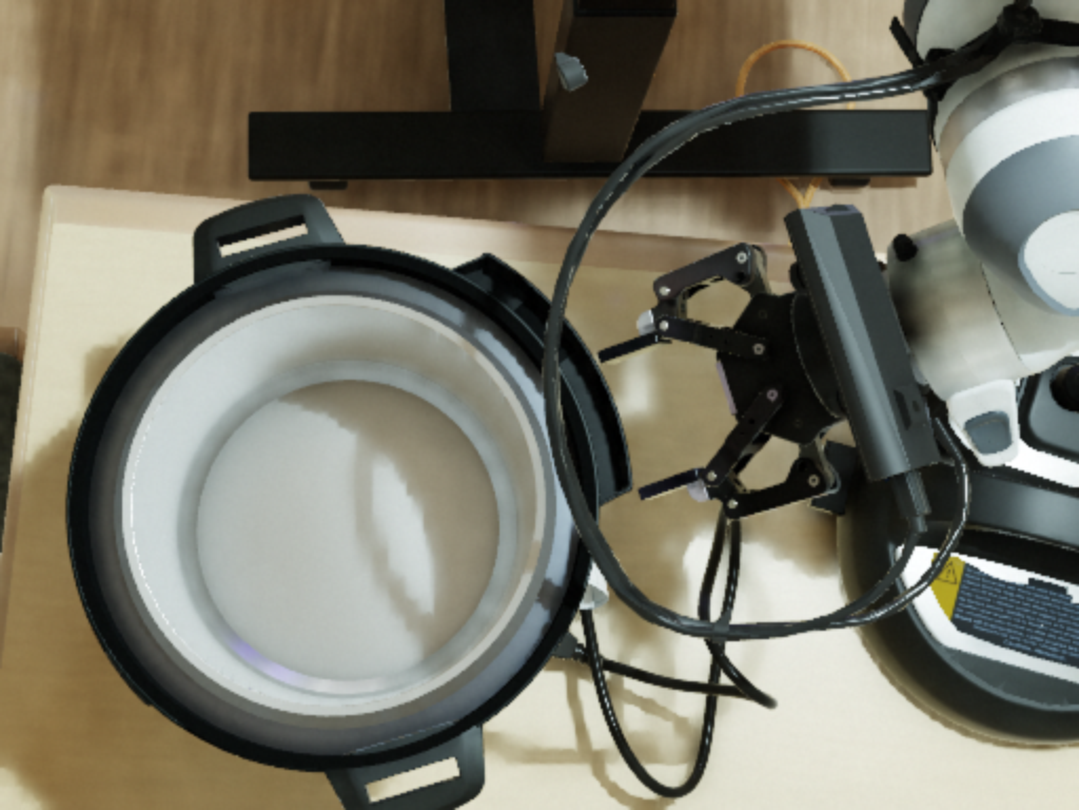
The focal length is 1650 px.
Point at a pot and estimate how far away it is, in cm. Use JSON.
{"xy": [386, 488], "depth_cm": 100.7}
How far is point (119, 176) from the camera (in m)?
1.847
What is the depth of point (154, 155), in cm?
185.3
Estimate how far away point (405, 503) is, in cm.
100.6
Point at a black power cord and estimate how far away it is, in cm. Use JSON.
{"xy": [591, 595], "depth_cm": 104.1}
